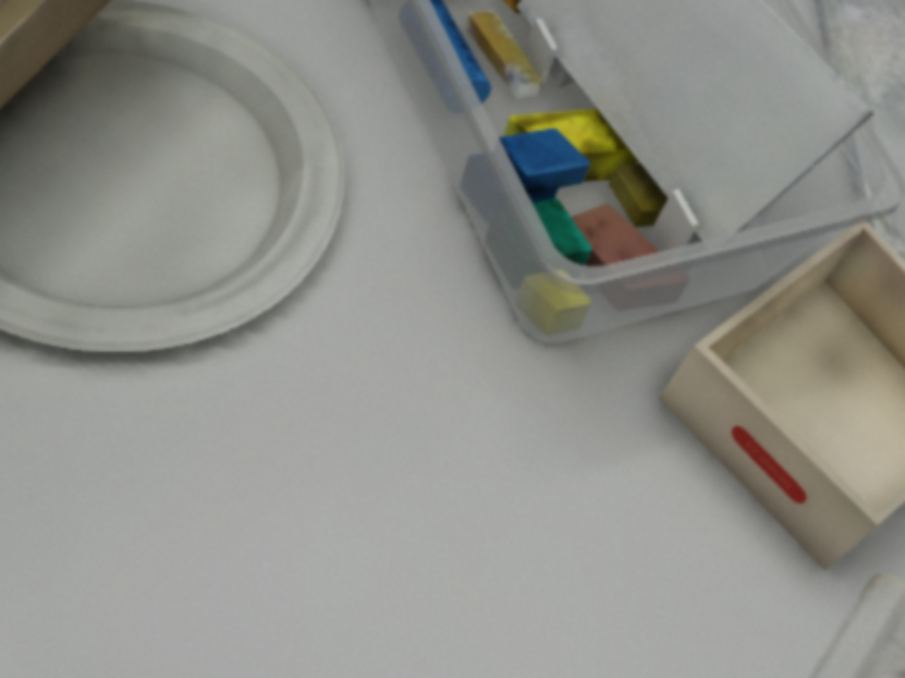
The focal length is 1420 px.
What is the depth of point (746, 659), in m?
0.70
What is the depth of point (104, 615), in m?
0.63
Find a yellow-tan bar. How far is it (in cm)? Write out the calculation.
Pixel: (517, 73)
Endpoints: (474, 11), (534, 95)
Size in pixels = sqrt((534 - 474)^2 + (95 - 11)^2) = 103 px
Actual size: about 6.4 cm
Distance = focal length * actual size / size in pixels = 1420 * 6.4 / 103 = 88.2 cm
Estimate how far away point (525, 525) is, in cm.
70.8
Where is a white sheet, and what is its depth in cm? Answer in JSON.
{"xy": [636, 6], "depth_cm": 81.2}
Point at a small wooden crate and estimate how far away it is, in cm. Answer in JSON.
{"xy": [894, 379], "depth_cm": 80.9}
